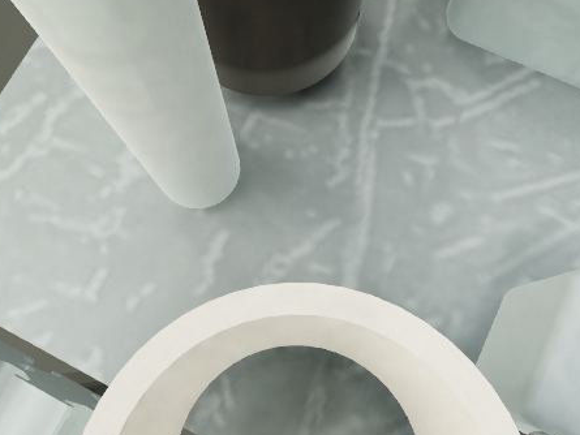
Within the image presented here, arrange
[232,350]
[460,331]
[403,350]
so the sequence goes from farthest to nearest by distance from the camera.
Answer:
[460,331], [232,350], [403,350]

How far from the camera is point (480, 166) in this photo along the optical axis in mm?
178

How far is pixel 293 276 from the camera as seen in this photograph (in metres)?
0.169

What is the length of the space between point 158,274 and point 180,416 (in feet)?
0.165

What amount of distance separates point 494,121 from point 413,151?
0.098ft

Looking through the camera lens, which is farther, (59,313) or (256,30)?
(59,313)

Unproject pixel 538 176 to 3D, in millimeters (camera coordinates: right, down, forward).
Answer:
(83, -14, 177)

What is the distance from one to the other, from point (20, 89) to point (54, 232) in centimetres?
5.6

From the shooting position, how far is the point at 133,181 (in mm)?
177

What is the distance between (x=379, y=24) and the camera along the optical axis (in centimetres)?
19.2

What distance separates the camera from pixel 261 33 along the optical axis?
141mm

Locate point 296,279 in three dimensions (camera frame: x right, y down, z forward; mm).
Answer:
(2, 20, 168)

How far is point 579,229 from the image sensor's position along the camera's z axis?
0.566ft

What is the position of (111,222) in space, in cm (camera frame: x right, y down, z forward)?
(-6.0, 0.2, 17.3)

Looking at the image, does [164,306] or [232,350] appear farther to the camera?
[164,306]

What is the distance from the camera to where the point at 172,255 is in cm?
17.0

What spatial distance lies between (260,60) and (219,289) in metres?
0.072

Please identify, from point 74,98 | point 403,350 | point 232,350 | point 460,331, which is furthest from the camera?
point 74,98

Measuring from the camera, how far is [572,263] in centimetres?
17.0

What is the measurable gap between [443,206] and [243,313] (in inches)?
3.98

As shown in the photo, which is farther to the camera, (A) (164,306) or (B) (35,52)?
(B) (35,52)

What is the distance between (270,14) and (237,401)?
11.2 centimetres

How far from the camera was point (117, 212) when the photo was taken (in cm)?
17.4
